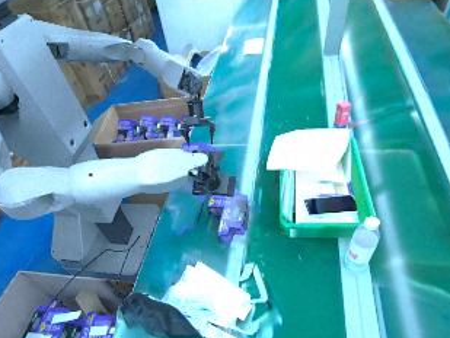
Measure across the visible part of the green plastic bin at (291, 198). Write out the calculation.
Actual size ≈ 28.5 cm
Opposite edges: (279, 205), (366, 182)
Size in the image = √((366 - 279)² + (205 - 182)²) = 90 px
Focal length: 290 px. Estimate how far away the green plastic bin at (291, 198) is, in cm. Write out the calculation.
Depth = focal length · actual size / size in the image = 290 · 28.5 / 90 = 91.8 cm
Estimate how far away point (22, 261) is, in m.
2.080
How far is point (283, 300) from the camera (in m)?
0.837
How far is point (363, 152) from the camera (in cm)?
115.0
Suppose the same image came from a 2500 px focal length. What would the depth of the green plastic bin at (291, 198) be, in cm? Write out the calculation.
Depth = focal length · actual size / size in the image = 2500 · 28.5 / 90 = 791.7 cm
